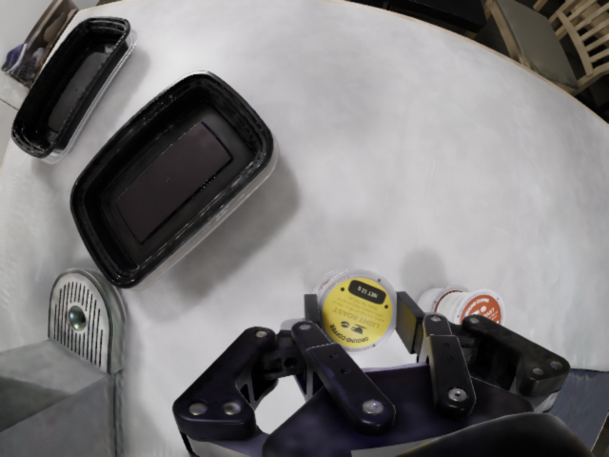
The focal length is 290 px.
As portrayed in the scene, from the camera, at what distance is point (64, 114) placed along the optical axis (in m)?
0.28

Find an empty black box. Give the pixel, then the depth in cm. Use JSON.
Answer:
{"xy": [140, 178], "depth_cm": 27.3}

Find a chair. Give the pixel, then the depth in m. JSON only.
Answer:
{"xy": [526, 41], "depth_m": 0.669}

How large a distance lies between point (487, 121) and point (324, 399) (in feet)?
1.20

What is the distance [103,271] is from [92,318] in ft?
0.19

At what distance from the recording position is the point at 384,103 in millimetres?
293

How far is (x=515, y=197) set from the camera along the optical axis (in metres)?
0.28

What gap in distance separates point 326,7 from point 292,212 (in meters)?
0.29

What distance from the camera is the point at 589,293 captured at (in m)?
0.27

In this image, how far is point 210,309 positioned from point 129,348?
0.383 ft

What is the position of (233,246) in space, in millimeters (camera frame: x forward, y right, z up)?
(275, -70, -17)

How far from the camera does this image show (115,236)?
10.51 inches

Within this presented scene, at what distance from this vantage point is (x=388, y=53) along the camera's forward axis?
30.2 cm

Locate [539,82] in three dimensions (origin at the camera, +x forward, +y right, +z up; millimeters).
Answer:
(304, 373, 232)

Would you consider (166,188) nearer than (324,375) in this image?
No

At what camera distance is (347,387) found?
72mm

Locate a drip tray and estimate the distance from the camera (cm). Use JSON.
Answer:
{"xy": [95, 312], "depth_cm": 23.2}

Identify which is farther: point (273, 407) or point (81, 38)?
point (81, 38)

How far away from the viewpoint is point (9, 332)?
0.844 feet

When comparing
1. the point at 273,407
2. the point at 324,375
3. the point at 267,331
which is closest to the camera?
the point at 324,375
